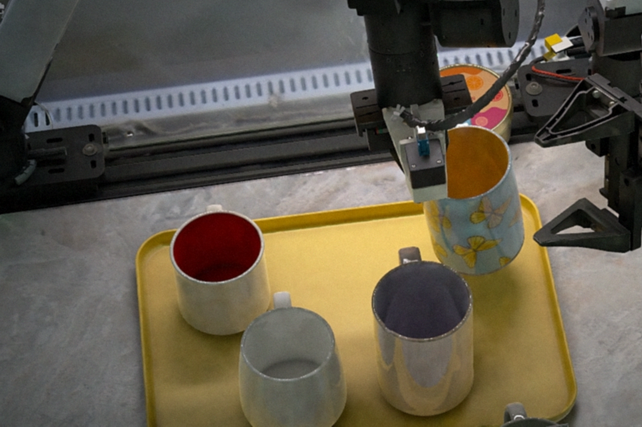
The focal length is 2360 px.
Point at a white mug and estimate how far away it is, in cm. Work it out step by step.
Pixel: (314, 387)
Opposite edges: (239, 359), (341, 359)
Size in pixels = 341 - 239 = 102 px
Real size: about 8.8 cm
Depth = focal length * real size / size in pixels = 2360 * 8.8 / 102 = 203.6 cm
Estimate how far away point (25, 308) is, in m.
2.159
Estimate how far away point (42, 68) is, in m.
2.100
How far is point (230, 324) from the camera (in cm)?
211.4
